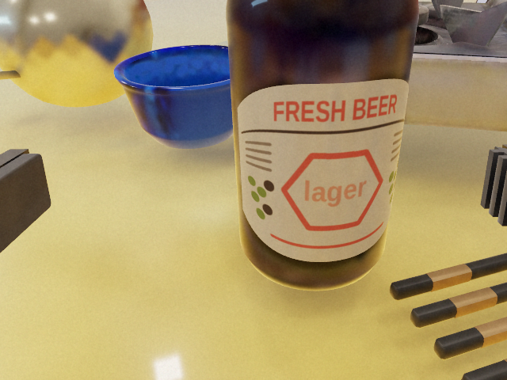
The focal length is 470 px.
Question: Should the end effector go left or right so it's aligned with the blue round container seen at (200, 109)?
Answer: left

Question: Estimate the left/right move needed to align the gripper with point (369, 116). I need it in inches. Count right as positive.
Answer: 1.4

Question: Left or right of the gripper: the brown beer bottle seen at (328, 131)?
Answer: right

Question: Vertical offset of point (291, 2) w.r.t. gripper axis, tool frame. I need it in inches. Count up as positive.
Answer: 1.3

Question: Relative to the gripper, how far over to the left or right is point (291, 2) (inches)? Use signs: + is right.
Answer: 0.3

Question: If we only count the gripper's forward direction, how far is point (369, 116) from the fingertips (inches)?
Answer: 3.1

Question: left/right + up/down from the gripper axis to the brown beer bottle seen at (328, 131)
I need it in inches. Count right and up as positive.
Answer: (0.8, -0.4)

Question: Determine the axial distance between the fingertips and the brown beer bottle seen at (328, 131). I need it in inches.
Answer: 2.9

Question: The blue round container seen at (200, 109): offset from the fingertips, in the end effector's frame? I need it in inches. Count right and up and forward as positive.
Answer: (-1.8, -1.3, 8.6)

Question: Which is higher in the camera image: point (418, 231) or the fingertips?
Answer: the fingertips

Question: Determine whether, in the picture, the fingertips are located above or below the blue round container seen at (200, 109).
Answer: below

